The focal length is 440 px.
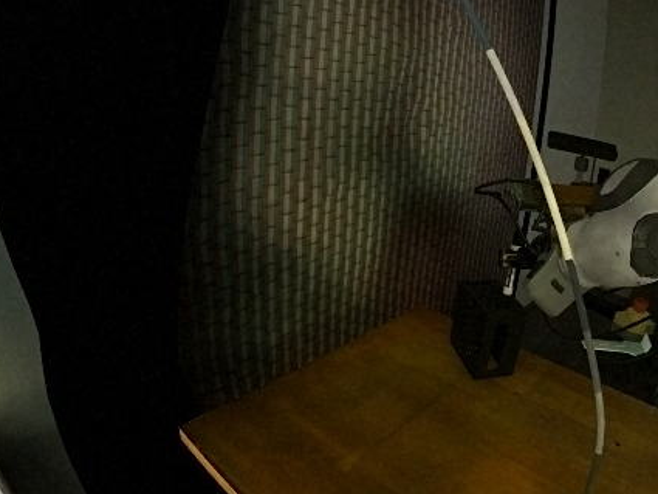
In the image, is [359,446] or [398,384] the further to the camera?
[398,384]

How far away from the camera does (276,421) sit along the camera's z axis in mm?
620

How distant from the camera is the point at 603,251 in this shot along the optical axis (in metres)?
0.40

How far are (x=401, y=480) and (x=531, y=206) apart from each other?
0.40 m

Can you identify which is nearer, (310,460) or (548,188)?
(548,188)

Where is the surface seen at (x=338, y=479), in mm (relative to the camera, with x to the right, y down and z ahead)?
(5, 298, 515)

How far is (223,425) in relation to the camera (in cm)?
60.9

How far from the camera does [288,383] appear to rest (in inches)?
27.94

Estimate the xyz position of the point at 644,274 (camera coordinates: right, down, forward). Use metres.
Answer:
(0.318, 0.023, 0.365)

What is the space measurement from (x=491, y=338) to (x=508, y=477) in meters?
0.24

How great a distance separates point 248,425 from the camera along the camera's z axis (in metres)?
0.61

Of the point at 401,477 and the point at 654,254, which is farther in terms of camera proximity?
the point at 401,477

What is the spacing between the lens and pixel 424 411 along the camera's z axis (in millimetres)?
640

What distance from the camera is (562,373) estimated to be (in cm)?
71.3

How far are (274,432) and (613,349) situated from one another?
764 mm

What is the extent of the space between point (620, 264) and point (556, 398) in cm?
37.3

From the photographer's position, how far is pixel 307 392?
68.7 centimetres

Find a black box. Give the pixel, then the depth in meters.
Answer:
(508, 318), 0.669 meters
